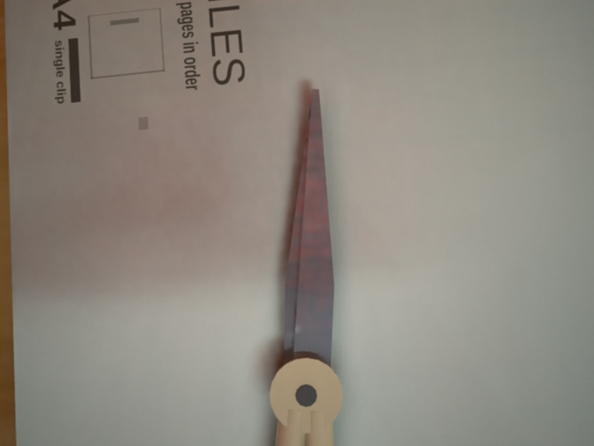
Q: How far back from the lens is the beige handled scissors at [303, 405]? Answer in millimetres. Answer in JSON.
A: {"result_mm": 171}
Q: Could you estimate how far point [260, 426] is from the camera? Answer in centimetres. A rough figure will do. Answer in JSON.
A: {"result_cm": 18}
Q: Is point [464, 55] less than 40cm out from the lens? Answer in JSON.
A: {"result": true}
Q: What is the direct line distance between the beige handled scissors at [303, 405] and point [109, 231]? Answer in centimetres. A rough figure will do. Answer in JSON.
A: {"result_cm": 8}
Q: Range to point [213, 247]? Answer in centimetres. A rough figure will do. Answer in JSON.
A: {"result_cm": 19}
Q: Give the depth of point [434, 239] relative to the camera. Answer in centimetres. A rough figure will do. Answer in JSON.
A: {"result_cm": 19}
